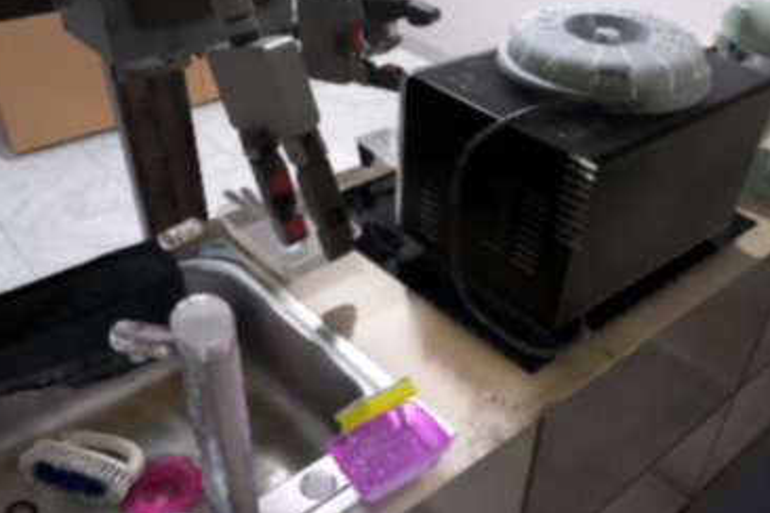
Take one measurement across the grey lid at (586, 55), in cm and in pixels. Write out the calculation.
Real size ~ 28.6 cm
Endpoints: (500, 43), (710, 73)
Size in the image = sqrt((710 - 500)**2 + (73 - 43)**2) = 212 px
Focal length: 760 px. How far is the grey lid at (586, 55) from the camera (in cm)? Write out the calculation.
Distance from the camera = focal length * real size / size in the image = 760 * 28.6 / 212 = 102.5 cm
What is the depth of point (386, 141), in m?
1.34
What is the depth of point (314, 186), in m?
1.02
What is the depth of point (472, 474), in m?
1.17
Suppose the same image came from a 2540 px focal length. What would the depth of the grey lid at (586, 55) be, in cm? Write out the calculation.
Distance from the camera = focal length * real size / size in the image = 2540 * 28.6 / 212 = 342.7 cm
